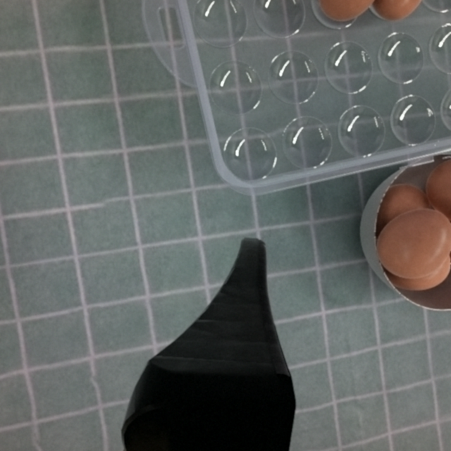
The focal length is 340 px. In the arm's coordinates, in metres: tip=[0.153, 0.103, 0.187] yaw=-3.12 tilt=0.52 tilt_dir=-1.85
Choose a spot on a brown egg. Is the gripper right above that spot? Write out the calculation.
Brown egg: pixel (425, 230)
Spot straight below the gripper: (255, 233)
Gap right in the picture ≈ 0.094 m
Gap up in the picture ≈ 0.005 m
Picture right, in the arm's axes = (cos(yaw), sin(yaw)) = (cos(-3.12), sin(-3.12)) = (-1.000, -0.022)
Picture up, in the arm's axes = (-sin(yaw), cos(yaw)) = (0.022, -1.000)
Move = gap right × picture right + gap up × picture up = 0.094 × (-1.000, -0.022) + 0.005 × (0.022, -1.000) = (-0.094, -0.007) m
New position = tip + move = (0.153, 0.103) + (-0.094, -0.007) = (0.059, 0.096) m
Distance to move = √((-0.094)² + (-0.007)²) = 0.094 m
Lined up (within 0.02 m)? 0.094 ≥ 0.02, so no
